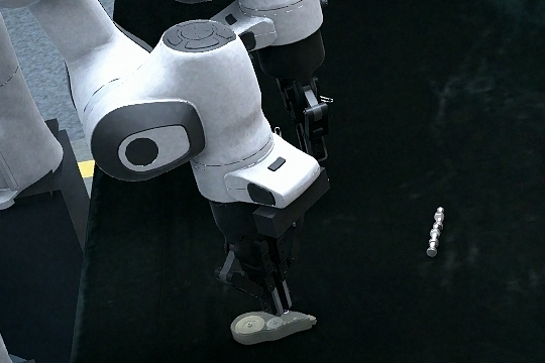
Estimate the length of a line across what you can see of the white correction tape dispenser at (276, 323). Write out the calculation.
Actual size ≈ 9.1 cm
Edge pixels: (231, 331), (314, 317)
Size in pixels = √((314 - 231)² + (331 - 317)²) = 84 px
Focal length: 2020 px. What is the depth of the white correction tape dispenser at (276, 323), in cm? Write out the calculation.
Depth = focal length × actual size / size in pixels = 2020 × 9.1 / 84 = 218.8 cm
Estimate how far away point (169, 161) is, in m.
1.970
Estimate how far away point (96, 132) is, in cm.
195.9
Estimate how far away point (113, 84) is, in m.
1.985
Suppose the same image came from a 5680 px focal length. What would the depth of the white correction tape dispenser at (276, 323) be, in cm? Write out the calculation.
Depth = focal length × actual size / size in pixels = 5680 × 9.1 / 84 = 615.3 cm
